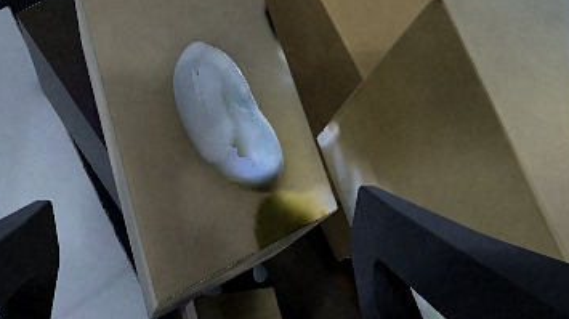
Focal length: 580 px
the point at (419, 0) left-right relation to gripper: Right
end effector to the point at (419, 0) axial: 152 mm
